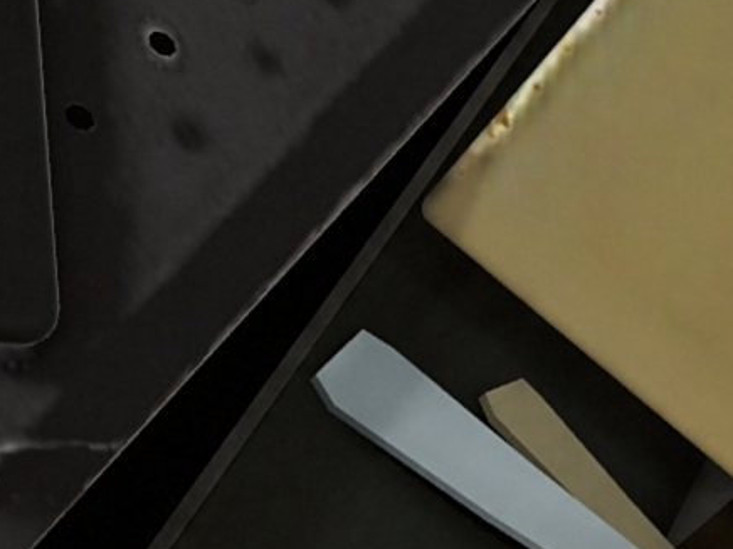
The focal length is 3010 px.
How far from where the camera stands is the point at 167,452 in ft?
2.724

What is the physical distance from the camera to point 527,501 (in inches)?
21.77

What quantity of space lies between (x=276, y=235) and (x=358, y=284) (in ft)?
0.411

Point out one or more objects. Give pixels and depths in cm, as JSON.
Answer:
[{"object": "long utensil", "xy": [419, 420], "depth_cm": 55.7}]

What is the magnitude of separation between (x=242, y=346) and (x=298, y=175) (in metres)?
0.338

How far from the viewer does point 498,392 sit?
574 mm

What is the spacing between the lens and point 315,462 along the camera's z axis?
0.544 metres

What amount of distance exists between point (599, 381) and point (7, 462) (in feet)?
0.718

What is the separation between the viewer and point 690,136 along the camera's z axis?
0.540 meters

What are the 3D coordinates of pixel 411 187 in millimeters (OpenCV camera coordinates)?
(9, -19, 640)

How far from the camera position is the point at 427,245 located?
59.4 cm

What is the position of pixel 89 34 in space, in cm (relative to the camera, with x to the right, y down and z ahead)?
(-4.1, -3.6, 45.6)

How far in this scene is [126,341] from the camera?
42.4 cm

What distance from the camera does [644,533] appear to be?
56.7cm

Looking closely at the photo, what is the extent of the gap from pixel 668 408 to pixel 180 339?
0.144 metres
